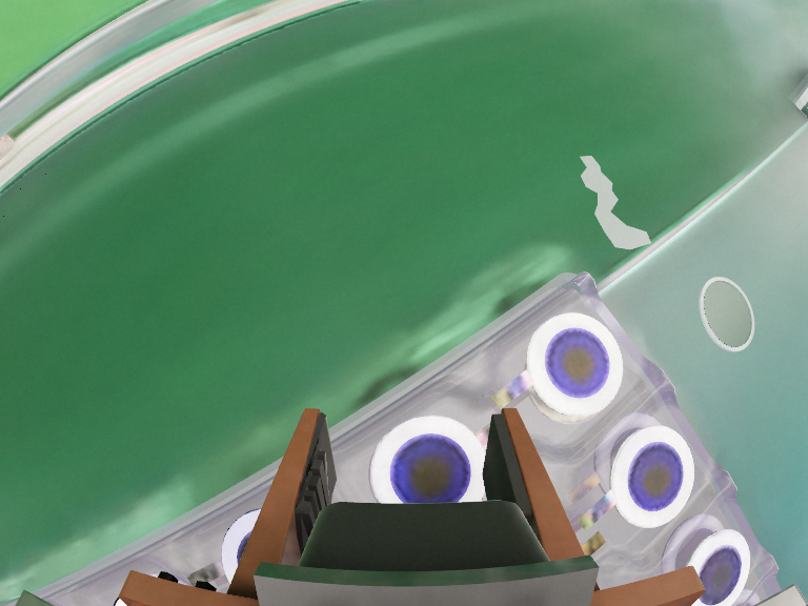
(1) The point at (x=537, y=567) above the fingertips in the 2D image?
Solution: No.
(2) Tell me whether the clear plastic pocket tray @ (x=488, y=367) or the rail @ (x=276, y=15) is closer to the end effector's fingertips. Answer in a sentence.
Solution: In the comparison of the clear plastic pocket tray @ (x=488, y=367) and the rail, the gripper's nearest is the clear plastic pocket tray.
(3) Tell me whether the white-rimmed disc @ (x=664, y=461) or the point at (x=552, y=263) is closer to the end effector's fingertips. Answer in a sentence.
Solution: In the comparison of the white-rimmed disc @ (x=664, y=461) and the point at (x=552, y=263), the gripper's nearest is the white-rimmed disc @ (x=664, y=461).
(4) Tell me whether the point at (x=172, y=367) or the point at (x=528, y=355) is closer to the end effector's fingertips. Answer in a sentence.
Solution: In the comparison of the point at (x=172, y=367) and the point at (x=528, y=355), the gripper's nearest is the point at (x=528, y=355).
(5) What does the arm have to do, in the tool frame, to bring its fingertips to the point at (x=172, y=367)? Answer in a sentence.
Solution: The gripper should go 4.6 inches to the left, 0.8 inches down and 2.6 inches forward.
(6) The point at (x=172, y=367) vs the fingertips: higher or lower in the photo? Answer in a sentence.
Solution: The point at (x=172, y=367) is higher in the photo.
